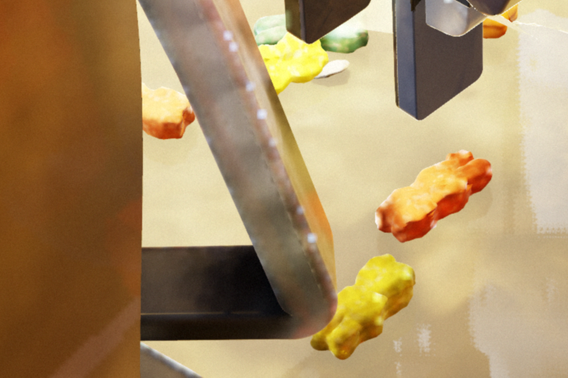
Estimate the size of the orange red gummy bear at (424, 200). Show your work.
True span ≈ 3.1 cm
Endpoints: (382, 231), (485, 159)
Span in pixels = sqrt((485 - 382)^2 + (231 - 159)^2) = 126 px
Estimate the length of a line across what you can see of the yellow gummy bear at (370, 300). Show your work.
True span ≈ 2.8 cm
Endpoints: (325, 350), (405, 264)
Span in pixels = sqrt((405 - 325)^2 + (350 - 264)^2) = 117 px
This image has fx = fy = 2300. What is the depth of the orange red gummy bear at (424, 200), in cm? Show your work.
Distance from the camera = focal length * true span / span in pixels = 2300 * 3.1 / 126 = 56.6 cm
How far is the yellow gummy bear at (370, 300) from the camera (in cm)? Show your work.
Distance from the camera = focal length * true span / span in pixels = 2300 * 2.8 / 117 = 55.0 cm
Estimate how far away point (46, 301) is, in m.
0.35
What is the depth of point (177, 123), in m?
0.57
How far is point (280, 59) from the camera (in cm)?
58.1
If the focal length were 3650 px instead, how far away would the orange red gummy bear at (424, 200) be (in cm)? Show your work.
Distance from the camera = focal length * true span / span in pixels = 3650 * 3.1 / 126 = 89.8 cm
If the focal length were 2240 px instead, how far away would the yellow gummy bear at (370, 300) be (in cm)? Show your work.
Distance from the camera = focal length * true span / span in pixels = 2240 * 2.8 / 117 = 53.6 cm
